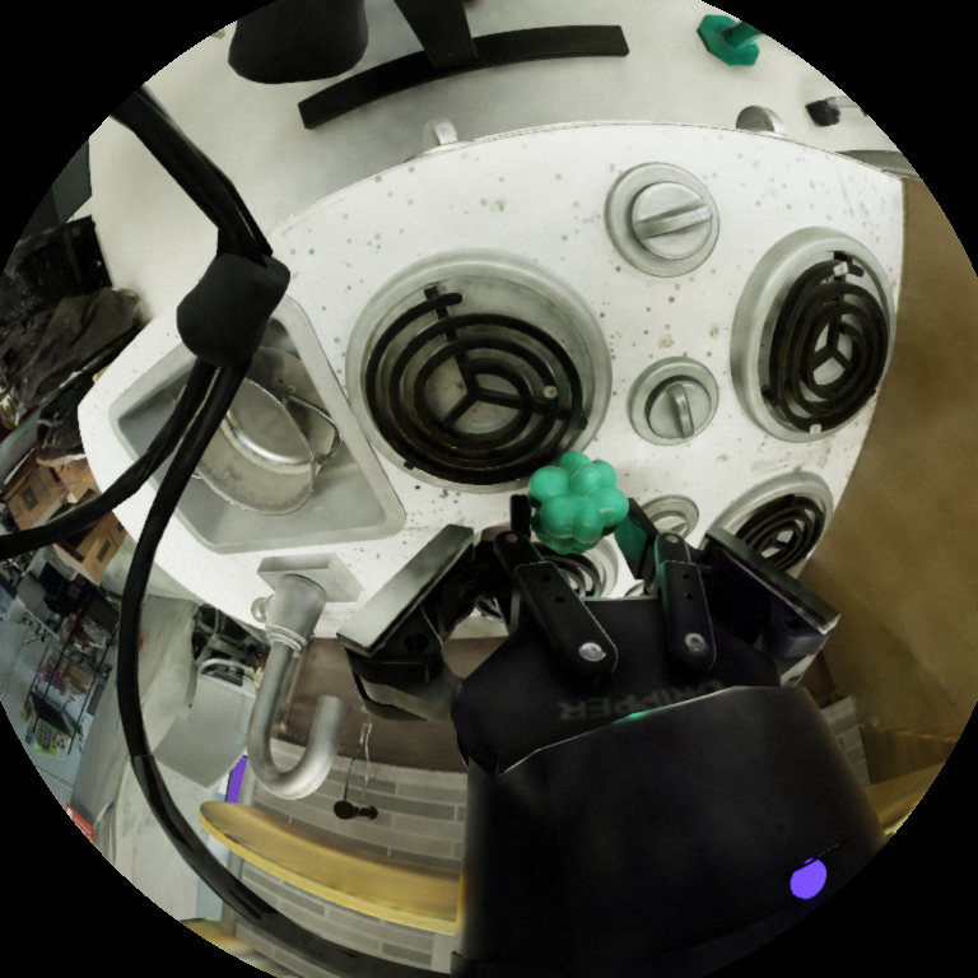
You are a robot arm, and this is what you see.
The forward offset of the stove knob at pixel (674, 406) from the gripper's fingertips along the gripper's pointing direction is 1.2 centimetres.
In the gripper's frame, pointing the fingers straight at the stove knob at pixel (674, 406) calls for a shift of 5.0 centimetres right and 5.0 centimetres up.
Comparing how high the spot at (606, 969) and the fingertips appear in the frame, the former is lower.
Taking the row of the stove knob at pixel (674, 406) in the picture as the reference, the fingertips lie below it.
